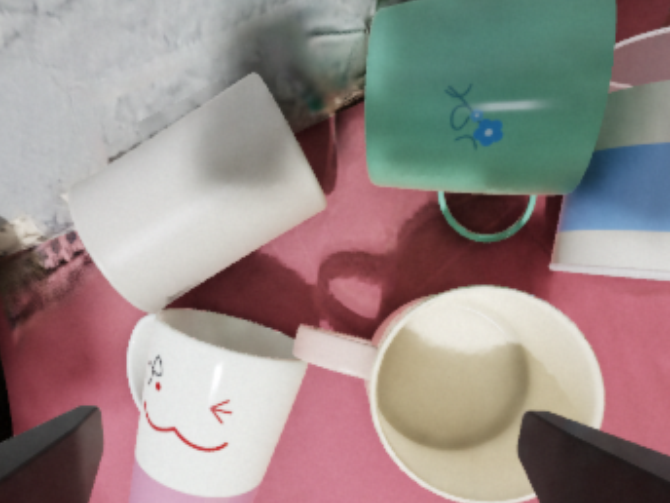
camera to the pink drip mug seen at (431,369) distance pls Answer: about 28.8 centimeters
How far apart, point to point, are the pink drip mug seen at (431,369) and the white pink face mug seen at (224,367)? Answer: about 12.0 centimeters
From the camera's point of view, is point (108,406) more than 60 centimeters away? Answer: nope
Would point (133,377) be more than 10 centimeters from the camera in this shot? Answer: yep
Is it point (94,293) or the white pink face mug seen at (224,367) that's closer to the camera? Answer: the white pink face mug seen at (224,367)
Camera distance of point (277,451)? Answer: about 29.6 centimeters
